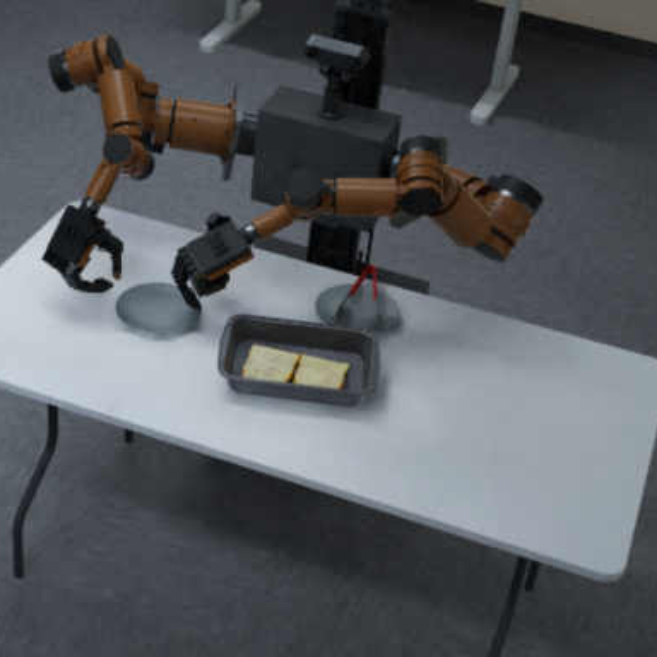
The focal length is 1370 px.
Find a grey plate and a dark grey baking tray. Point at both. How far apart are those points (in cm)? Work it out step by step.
Grey plate: pixel (154, 305), depth ≈ 327.3 cm
Dark grey baking tray: pixel (267, 334), depth ≈ 317.7 cm
Difference in the image plane ≈ 27.5 cm
Depth difference = 327.3 - 317.7 = 9.6 cm
Straight-line distance = √(difference in the image plane² + depth difference²) = √(27.5² + 9.6²) = 29.1 cm
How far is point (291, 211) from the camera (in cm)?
312.6
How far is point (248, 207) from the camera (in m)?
5.081
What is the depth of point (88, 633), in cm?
341.6
